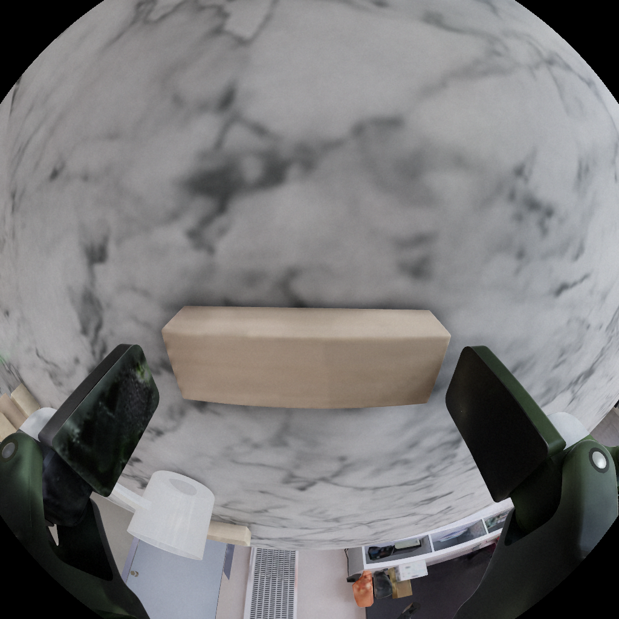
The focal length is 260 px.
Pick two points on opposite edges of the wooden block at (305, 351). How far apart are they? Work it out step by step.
True span ≈ 2.8 cm
Opposite edges: (304, 407), (306, 307)
Apparent span = √((306 - 304)² + (407 - 307)²) = 100 px
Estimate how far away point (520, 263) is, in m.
0.065
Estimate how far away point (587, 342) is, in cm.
8.0
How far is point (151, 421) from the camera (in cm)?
9.9
